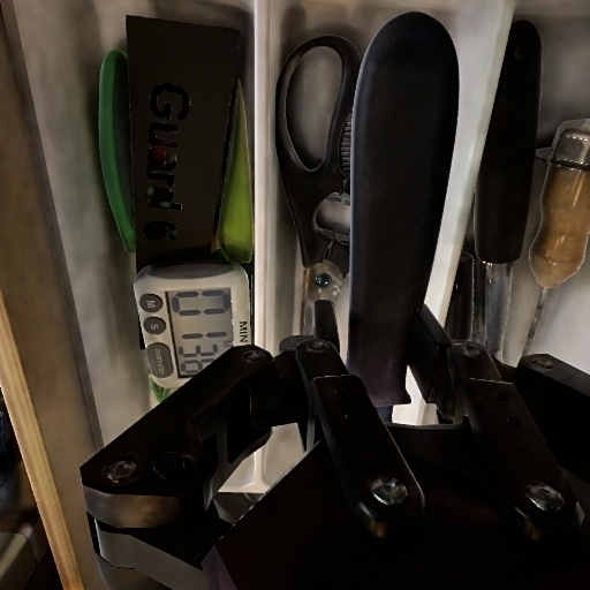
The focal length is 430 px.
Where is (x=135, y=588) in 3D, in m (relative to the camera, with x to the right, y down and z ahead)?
(-0.030, 0.056, 0.082)

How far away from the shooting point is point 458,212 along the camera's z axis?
19.4 cm

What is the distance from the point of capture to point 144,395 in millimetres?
296

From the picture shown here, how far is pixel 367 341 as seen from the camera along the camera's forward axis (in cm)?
15.9

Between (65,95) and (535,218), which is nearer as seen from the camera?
(65,95)

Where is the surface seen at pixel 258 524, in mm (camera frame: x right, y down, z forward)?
(-6, 38, 72)

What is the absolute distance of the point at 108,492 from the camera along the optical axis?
0.074m

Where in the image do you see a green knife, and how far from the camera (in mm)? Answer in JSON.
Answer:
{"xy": [228, 237], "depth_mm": 238}

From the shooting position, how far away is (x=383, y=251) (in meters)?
0.145

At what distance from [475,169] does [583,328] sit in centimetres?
12.4

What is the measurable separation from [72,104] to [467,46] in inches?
7.15

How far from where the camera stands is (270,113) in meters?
0.183

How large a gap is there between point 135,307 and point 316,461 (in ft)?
0.686

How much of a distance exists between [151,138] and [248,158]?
0.156ft

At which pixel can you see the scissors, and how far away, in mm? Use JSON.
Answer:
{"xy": [299, 187], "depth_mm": 220}

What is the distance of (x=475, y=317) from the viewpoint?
0.260 m

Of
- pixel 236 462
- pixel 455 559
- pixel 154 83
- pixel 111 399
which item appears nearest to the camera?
pixel 455 559

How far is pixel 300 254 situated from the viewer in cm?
25.0

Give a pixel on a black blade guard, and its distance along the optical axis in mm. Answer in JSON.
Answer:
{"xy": [173, 97], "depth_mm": 195}

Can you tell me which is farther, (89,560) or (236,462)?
(89,560)

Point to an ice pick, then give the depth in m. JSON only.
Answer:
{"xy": [572, 228], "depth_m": 0.213}
